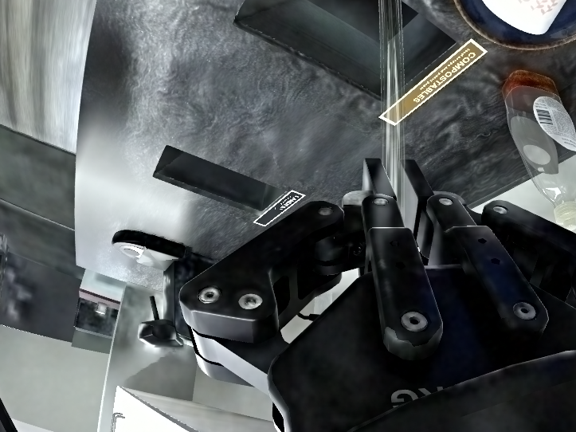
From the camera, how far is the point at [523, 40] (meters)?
0.369 meters
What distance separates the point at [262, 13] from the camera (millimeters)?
476 millimeters
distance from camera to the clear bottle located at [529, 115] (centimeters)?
39.0 centimeters
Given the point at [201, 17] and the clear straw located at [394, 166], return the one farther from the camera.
The point at [201, 17]
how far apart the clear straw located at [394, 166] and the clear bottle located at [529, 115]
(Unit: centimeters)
35.4 centimeters
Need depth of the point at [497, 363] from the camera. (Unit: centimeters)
6.9 centimeters
